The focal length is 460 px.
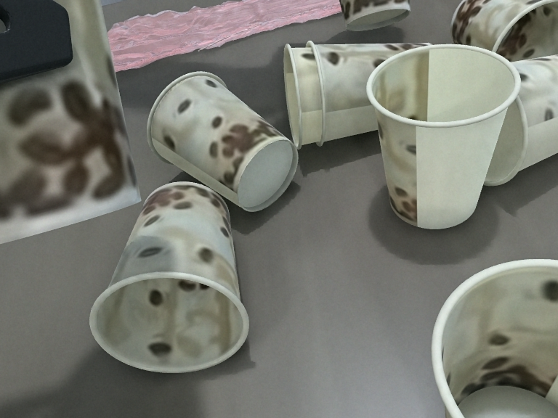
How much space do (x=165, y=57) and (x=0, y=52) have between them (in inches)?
17.85

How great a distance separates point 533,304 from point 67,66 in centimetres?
17.9

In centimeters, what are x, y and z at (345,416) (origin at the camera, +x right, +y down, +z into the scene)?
(3.3, 10.2, 22.6)

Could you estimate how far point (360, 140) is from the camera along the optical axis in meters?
0.367

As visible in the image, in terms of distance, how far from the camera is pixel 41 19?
0.115 metres

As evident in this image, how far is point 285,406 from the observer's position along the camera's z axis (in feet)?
0.772

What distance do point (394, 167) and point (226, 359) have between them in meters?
0.146

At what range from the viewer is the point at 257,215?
33.2cm

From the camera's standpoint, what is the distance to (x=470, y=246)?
28.0 centimetres

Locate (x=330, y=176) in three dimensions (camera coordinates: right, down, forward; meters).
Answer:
(0.038, -0.024, 0.345)

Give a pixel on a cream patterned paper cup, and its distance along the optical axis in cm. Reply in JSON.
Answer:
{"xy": [202, 108], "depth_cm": 31.6}

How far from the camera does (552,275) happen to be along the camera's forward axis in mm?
164

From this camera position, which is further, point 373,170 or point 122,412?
point 373,170

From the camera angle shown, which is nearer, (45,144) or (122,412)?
(45,144)

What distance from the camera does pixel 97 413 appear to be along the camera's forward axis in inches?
9.91

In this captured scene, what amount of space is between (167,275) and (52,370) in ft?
0.411

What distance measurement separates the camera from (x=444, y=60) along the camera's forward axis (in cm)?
27.7

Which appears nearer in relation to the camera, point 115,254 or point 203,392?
point 203,392
